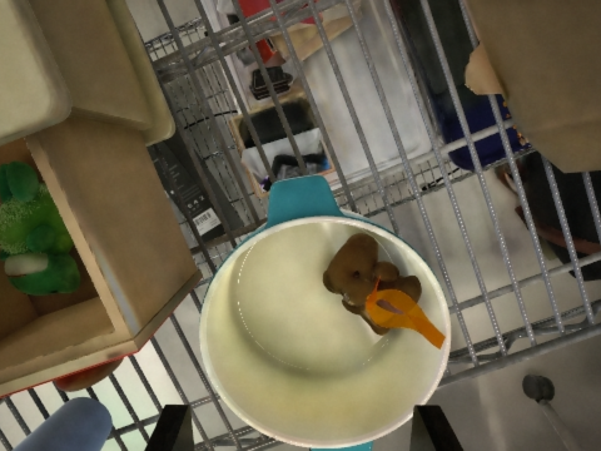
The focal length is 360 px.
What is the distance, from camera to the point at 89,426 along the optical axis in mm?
231

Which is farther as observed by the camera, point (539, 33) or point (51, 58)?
point (539, 33)

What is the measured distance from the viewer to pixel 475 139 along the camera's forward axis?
0.22 metres

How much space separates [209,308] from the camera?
7.09 inches

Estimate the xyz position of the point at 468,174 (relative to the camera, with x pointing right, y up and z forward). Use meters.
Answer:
(0.373, 0.112, 0.805)

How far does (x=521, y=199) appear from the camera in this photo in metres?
0.23

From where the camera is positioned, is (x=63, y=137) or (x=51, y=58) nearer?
(x=51, y=58)

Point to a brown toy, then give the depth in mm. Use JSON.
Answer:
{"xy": [362, 288], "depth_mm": 204}

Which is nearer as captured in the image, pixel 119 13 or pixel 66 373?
pixel 66 373

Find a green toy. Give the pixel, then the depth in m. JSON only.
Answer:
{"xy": [36, 256], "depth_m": 0.192}

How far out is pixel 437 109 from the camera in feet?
1.87

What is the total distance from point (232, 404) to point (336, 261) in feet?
0.31

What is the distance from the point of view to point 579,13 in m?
0.17

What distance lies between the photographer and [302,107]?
1.825ft

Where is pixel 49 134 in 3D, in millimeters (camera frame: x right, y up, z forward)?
(-92, 33, 129)

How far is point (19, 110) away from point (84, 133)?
4.2 cm

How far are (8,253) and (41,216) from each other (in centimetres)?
3.5

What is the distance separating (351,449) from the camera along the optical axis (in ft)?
0.63

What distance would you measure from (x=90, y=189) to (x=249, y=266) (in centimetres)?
11.1
